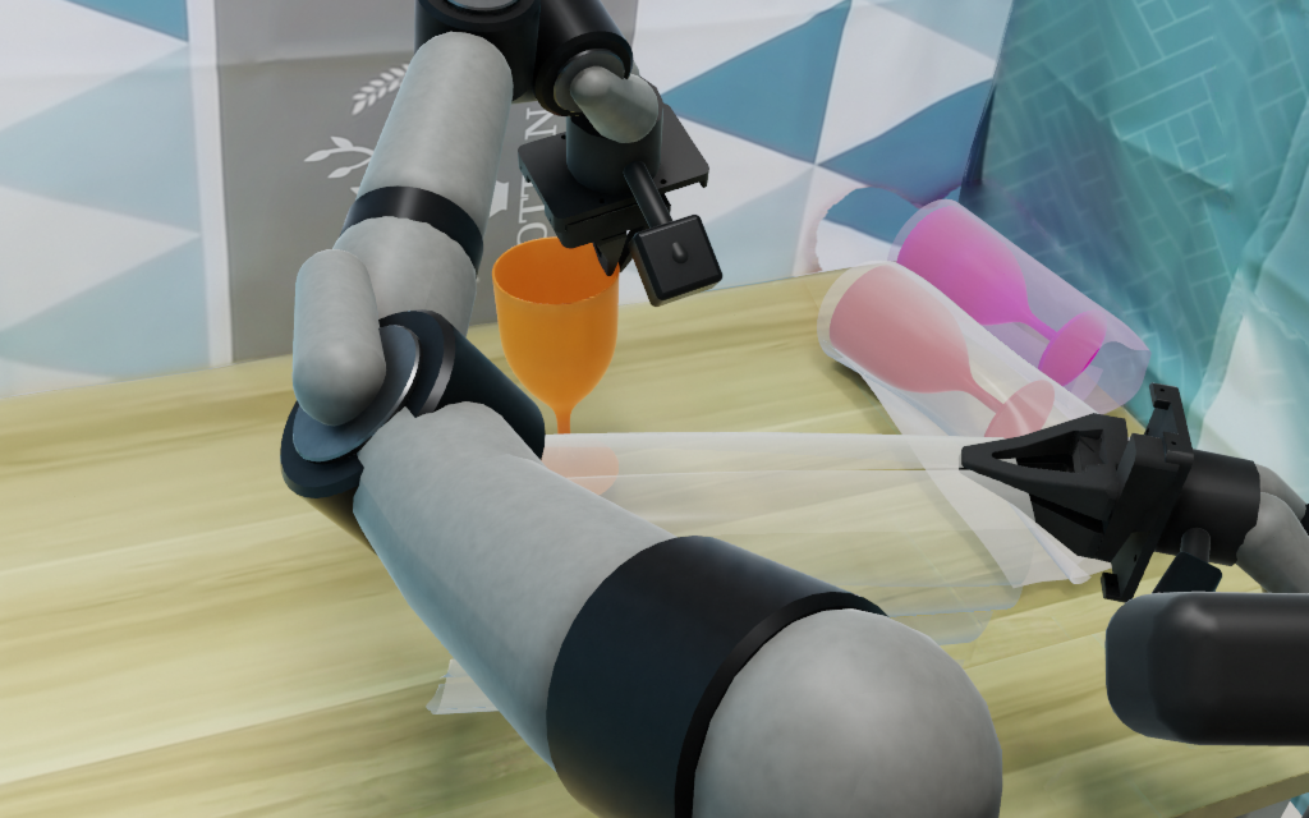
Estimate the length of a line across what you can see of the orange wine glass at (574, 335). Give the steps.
Actual size ~ 7.7 cm
Edges: (500, 335), (617, 335)
Apparent size = 617 - 500 = 117 px
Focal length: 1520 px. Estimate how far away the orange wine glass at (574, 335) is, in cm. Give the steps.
Depth = focal length * actual size / apparent size = 1520 * 7.7 / 117 = 100.0 cm
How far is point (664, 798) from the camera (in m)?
0.38
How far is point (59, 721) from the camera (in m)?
0.89
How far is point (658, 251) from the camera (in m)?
0.86
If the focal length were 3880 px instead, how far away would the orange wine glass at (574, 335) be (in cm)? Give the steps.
Depth = focal length * actual size / apparent size = 3880 * 7.7 / 117 = 255.4 cm
